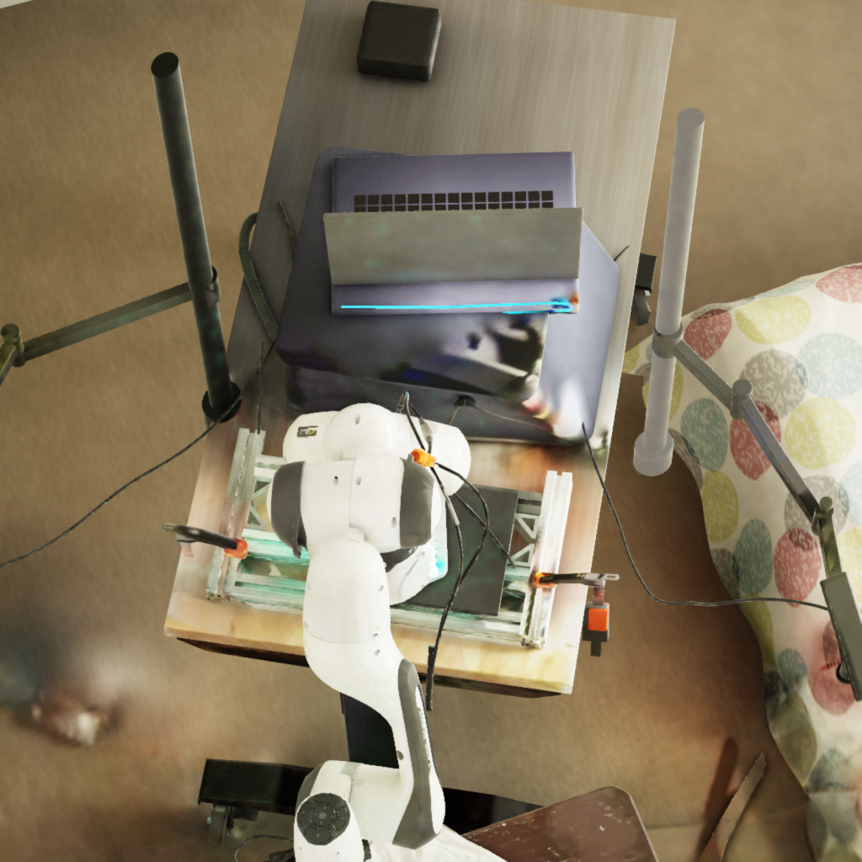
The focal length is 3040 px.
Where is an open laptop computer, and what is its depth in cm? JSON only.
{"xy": [521, 204], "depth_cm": 452.3}
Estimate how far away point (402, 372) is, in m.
4.414
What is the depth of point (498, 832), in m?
4.324
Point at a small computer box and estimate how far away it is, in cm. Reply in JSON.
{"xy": [396, 39], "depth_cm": 490.8}
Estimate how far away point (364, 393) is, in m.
4.493
